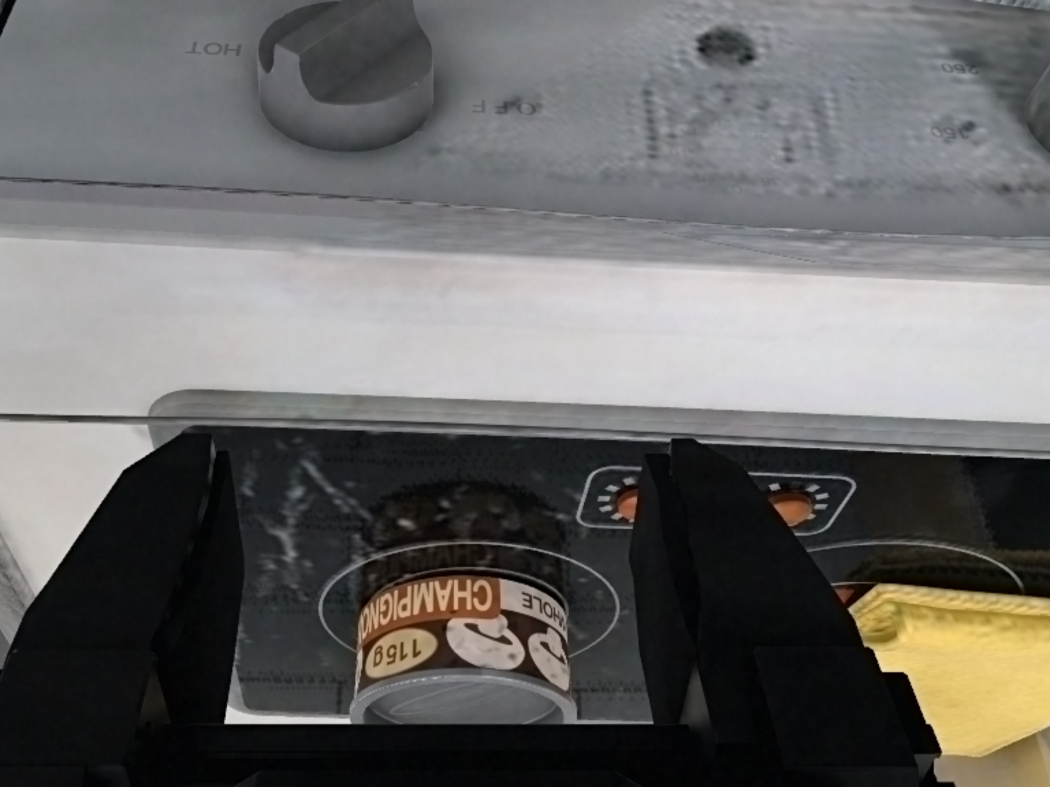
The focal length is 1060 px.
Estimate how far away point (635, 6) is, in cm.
28.0
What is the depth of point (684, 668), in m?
0.111
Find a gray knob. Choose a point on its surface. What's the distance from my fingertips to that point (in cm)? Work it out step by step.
Where the fingertips would meet: at (439, 487), depth ~ 14.2 cm
Gray knob: at (362, 74), depth ~ 23.4 cm
Forward = object depth - fingertip depth = 23.4 - 14.2 = 9.2 cm
Right of the fingertips ~ -1.7 cm
Down from the fingertips ~ -8.3 cm
Distance = sqrt(forward**2 + right**2 + down**2) = sqrt(9.2**2 + (-1.7)**2 + (-8.3)**2) = 12.5 cm
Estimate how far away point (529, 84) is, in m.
0.256
